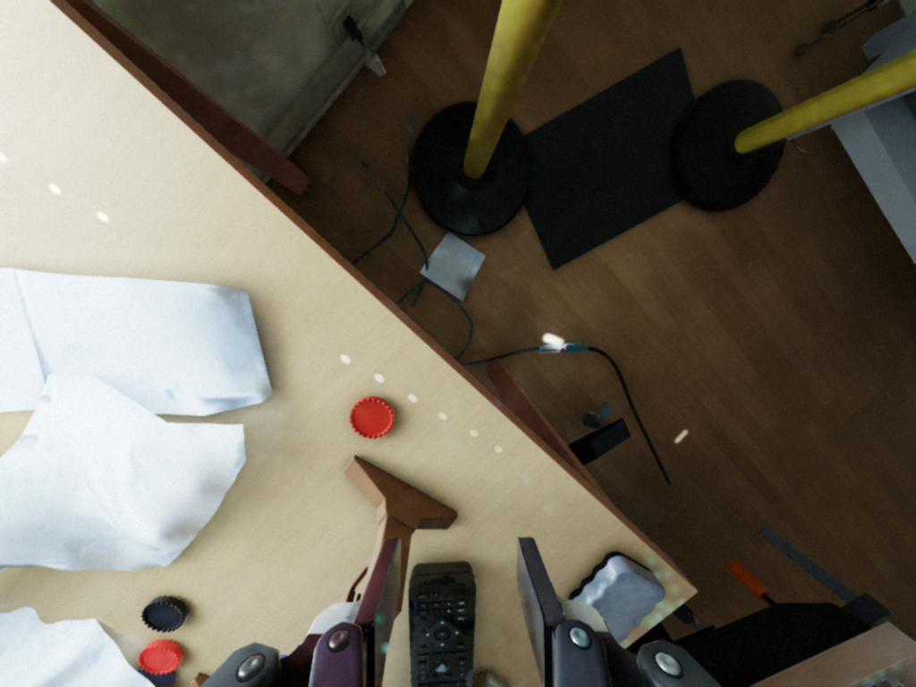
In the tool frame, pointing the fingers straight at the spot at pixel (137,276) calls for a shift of 21.0 cm left and 13.3 cm up.
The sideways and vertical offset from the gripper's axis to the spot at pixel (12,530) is 28.4 cm left and 2.9 cm down.
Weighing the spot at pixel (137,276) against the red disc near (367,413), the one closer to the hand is the red disc near (367,413).
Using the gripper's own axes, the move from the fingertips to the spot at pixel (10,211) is 27.3 cm left, 17.0 cm up and 5.5 cm forward.
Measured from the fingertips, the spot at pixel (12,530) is 29.2 cm away.
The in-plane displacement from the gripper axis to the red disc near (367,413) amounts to 6.8 cm left and 3.7 cm up.
